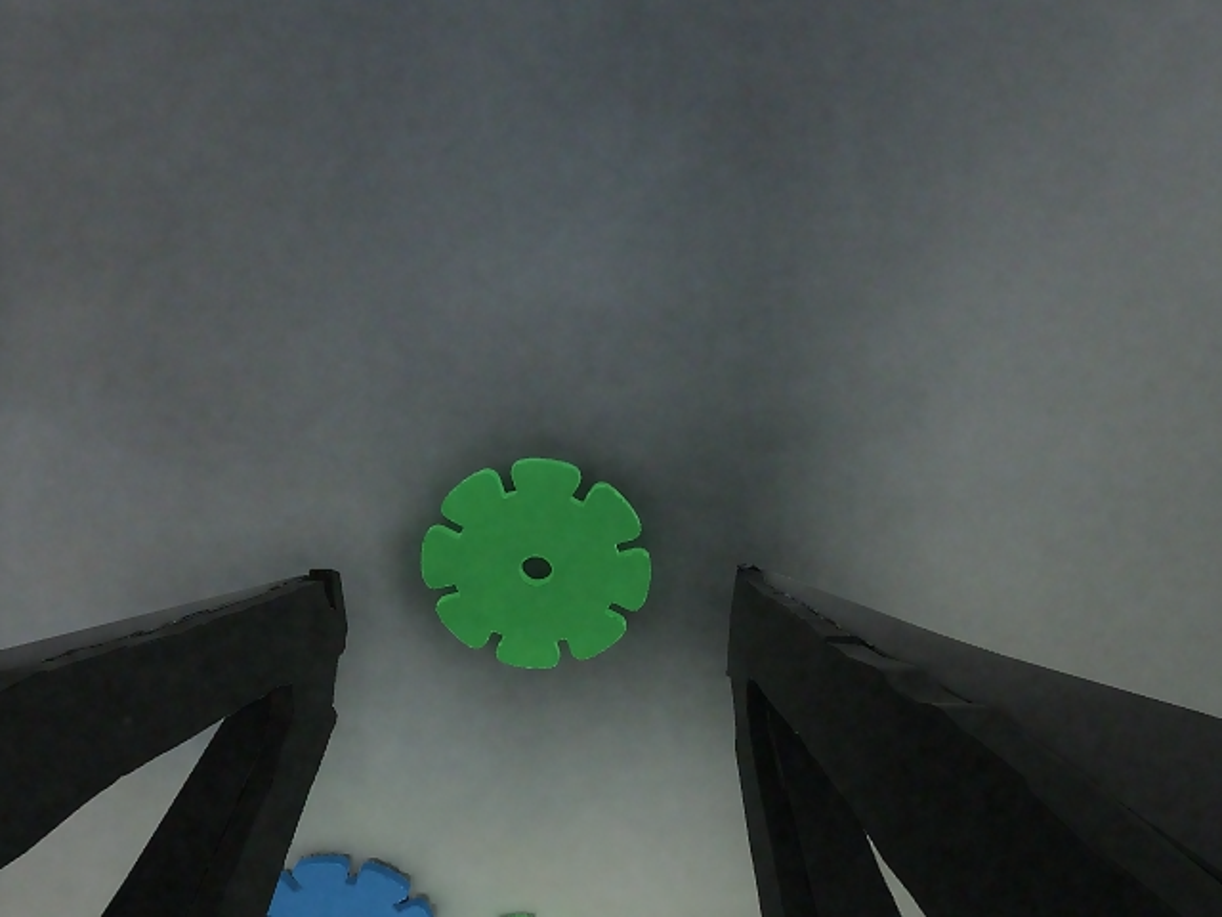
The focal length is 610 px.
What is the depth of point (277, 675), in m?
0.06
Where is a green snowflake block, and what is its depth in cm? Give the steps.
Location: (478, 549)
Edge pixels: (443, 514), (610, 603)
Size in the image = sqrt((610 - 443)^2 + (603 - 514)^2) = 189 px
True size: about 2.8 cm
Depth = focal length * true size / size in the image = 610 * 2.8 / 189 = 9.0 cm
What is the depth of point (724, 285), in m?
0.08
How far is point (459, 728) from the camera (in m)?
0.10
